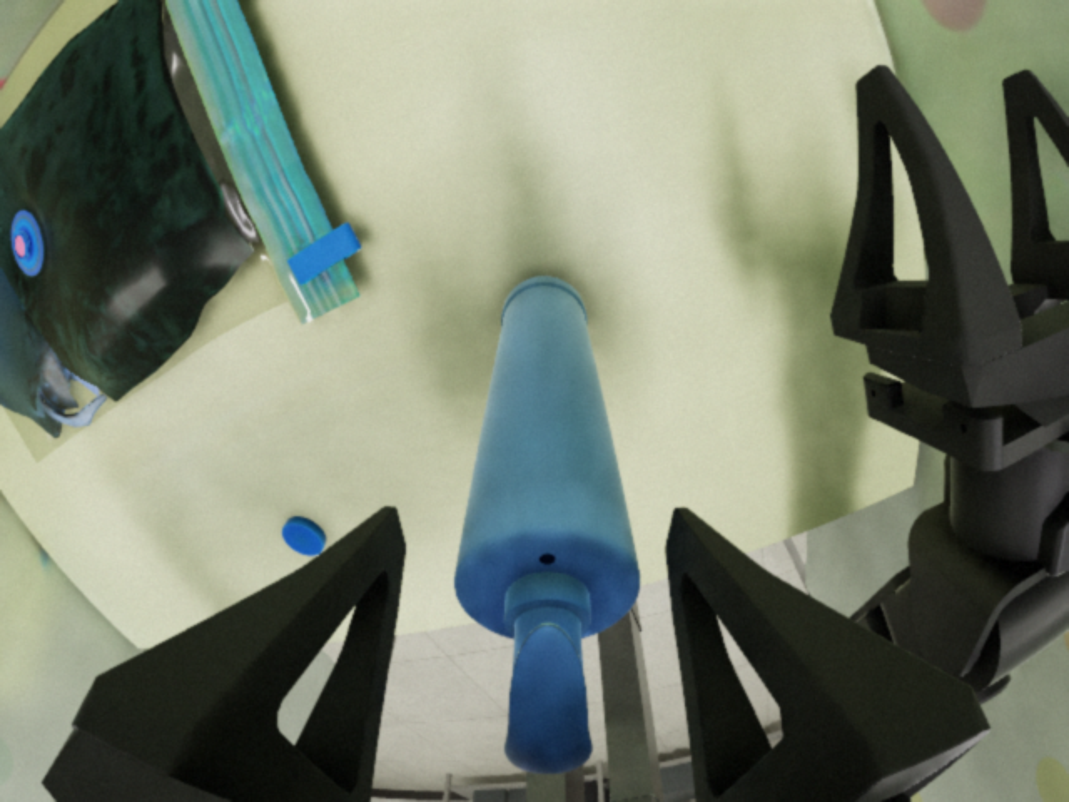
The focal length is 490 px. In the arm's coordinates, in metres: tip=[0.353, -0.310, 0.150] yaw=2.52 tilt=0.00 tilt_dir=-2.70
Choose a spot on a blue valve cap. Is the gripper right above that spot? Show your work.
Blue valve cap: at (296, 537)
Spot straight below the gripper: (538, 306)
Error right in the picture ≈ -0.189 m
Error up in the picture ≈ -0.177 m
Picture right, in the arm's axes = (cos(yaw), sin(yaw)) = (cos(2.52), sin(2.52)) = (-0.813, 0.582)
Picture up, in the arm's axes = (-sin(yaw), cos(yaw)) = (-0.582, -0.813)
Move = error right * picture right + error up * picture up = -0.189 * (-0.813, 0.582) + (-0.177) * (-0.582, -0.813) = (0.257, 0.034) m
Goal = tip + move = (0.353, -0.310) + (0.257, 0.034) = (0.610, -0.276) m
Length of the move = sqrt(0.257^2 + 0.034^2) = 0.259 m
Lined up (within 0.02 m)? 0.259 >= 0.02, so no
